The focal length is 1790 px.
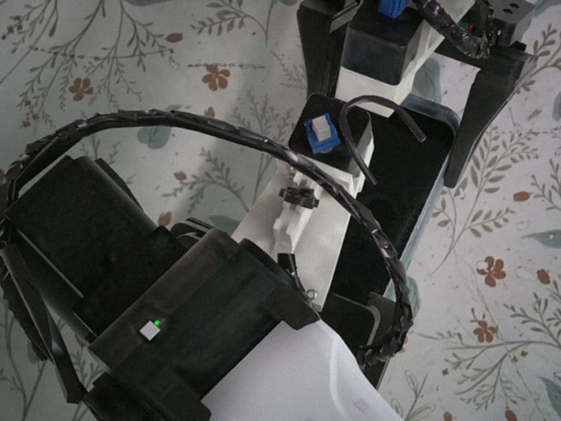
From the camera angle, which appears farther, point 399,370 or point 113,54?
point 113,54

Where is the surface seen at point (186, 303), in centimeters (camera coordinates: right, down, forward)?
(-3.4, 3.4, 65.6)

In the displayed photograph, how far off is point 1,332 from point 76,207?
32.4cm

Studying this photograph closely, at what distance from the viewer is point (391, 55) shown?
84.3 centimetres

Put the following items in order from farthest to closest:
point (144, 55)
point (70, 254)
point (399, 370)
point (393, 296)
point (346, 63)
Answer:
point (144, 55) > point (399, 370) > point (393, 296) > point (346, 63) > point (70, 254)

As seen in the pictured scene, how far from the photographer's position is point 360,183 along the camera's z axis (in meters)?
0.84

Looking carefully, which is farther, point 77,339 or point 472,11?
point 77,339

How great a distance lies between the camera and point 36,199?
719 mm

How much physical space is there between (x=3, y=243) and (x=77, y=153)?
0.34m

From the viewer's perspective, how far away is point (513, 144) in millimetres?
1041

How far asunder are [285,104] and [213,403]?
0.45m

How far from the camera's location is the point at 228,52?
1.07 meters

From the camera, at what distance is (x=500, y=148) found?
1.04 meters

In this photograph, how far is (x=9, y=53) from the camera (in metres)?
1.08

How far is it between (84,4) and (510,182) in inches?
11.03

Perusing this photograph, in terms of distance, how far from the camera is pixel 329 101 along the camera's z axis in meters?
0.82

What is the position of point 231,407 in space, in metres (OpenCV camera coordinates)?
(-0.017, 0.069, 0.628)

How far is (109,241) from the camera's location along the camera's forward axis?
717 mm

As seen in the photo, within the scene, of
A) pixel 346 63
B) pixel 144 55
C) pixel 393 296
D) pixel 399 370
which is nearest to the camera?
pixel 346 63

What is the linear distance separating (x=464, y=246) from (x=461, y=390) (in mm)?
84

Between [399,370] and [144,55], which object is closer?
[399,370]

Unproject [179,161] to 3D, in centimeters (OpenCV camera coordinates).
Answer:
(-5.9, -2.9, 105.1)

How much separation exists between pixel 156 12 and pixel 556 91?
0.24 meters
